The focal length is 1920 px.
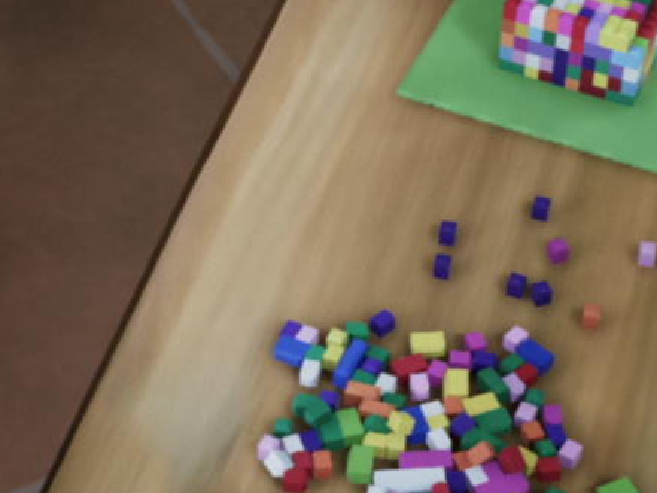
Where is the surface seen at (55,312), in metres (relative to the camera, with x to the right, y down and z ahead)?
(-0.228, 0.055, 1.608)

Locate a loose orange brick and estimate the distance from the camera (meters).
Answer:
(385,408), 0.905 meters

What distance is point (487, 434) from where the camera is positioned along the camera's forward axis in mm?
899

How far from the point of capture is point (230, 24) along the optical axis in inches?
73.65

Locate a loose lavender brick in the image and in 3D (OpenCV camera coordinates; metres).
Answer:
(571, 450), at (0.113, 0.095, 0.892)

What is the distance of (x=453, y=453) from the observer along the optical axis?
0.902 metres

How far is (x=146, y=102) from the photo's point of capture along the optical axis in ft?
5.878

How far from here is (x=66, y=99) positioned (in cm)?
179.4

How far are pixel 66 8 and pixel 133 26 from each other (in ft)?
0.239

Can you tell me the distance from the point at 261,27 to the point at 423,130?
2.730ft

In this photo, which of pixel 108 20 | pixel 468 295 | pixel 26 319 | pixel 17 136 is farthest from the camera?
pixel 108 20

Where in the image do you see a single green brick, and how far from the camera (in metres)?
(620,489), 0.877 metres

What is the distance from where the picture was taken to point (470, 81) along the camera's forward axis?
3.542 feet

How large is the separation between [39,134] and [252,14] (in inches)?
10.19

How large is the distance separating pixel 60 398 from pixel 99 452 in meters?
0.651

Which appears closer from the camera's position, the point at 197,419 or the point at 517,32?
the point at 197,419

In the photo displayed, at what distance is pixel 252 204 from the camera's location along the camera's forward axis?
1017 millimetres

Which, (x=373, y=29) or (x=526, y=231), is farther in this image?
(x=373, y=29)

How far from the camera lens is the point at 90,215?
1.688 meters

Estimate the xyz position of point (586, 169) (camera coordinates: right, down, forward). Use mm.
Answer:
(140, -42, 1037)

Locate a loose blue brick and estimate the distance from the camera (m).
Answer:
[295,356], 0.932 m

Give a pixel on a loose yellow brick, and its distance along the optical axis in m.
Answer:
(486, 402), 0.912 m
